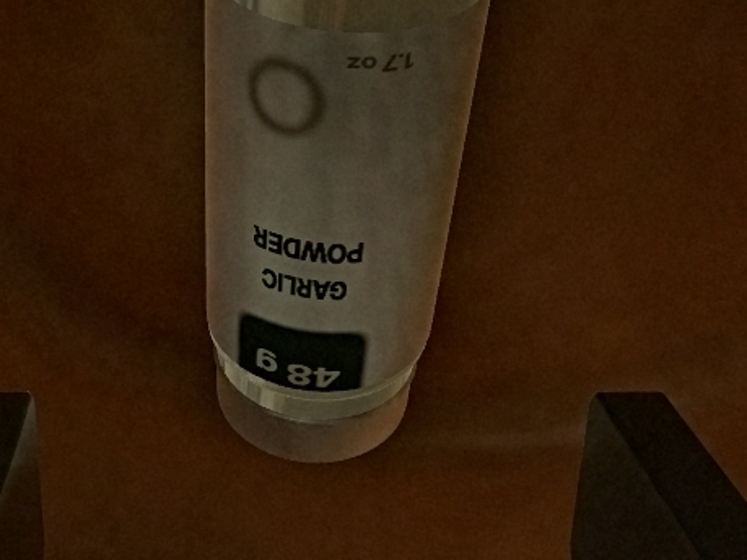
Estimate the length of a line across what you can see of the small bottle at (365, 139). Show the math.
Physical span ~ 4.1 cm
Endpoints: (205, 139), (465, 139)
Span in pixels = 465 - 205 = 260 px
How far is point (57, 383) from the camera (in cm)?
25.4
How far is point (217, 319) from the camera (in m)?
0.222
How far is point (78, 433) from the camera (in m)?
0.251
